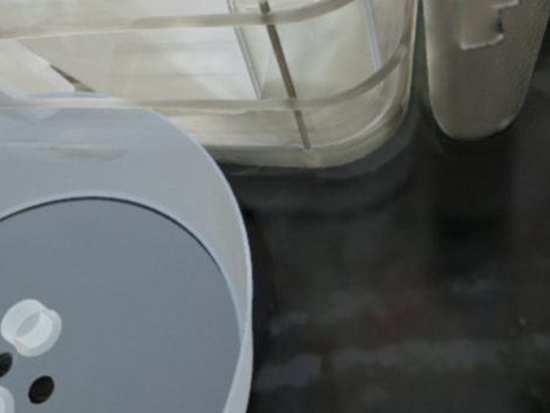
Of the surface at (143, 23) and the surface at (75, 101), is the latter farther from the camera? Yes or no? Yes
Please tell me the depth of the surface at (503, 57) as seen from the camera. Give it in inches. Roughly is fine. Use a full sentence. The z-distance from the camera to the surface at (503, 57) is 10 in.
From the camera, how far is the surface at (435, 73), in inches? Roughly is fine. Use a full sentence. The z-distance from the camera to the surface at (435, 73) is 11 in.
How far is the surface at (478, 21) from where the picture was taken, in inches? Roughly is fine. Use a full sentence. The camera sees the surface at (478, 21) at a depth of 9 in.
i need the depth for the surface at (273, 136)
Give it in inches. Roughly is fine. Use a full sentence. Along the camera's viewing axis, the surface at (273, 136) is 13 in out.
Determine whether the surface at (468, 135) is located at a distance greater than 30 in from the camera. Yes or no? No
